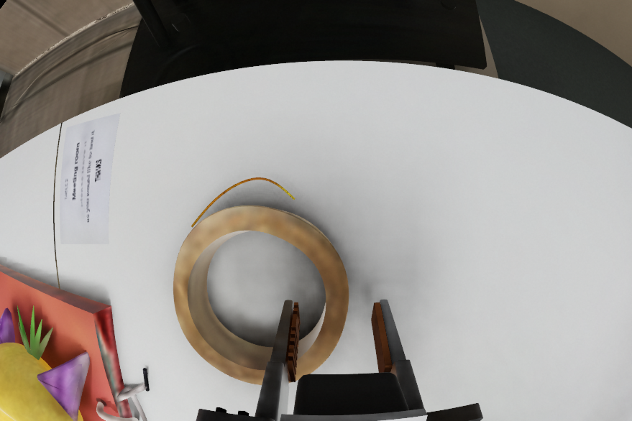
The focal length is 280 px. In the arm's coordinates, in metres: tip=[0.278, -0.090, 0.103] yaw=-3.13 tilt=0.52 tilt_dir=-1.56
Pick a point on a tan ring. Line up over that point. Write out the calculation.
Tan ring: at (265, 220)
Spot straight below the gripper: (334, 299)
Gap right in the image ≈ -0.035 m
Gap up in the image ≈ 0.047 m
Image right, in the arm's axes = (cos(yaw), sin(yaw)) = (cos(-3.13), sin(-3.13)) = (-1.000, -0.012)
Image up, in the arm's axes = (-sin(yaw), cos(yaw)) = (0.012, -1.000)
Move = gap right × image right + gap up × image up = -0.035 × (-1.000, -0.012) + 0.047 × (0.012, -1.000) = (0.036, -0.047) m
Goal = tip + move = (0.278, -0.090) + (0.036, -0.047) = (0.314, -0.137) m
Length of the move = √(0.036² + (-0.047)²) = 0.059 m
Lined up before the move (within 0.02 m)? 0.059 ≥ 0.02, so no
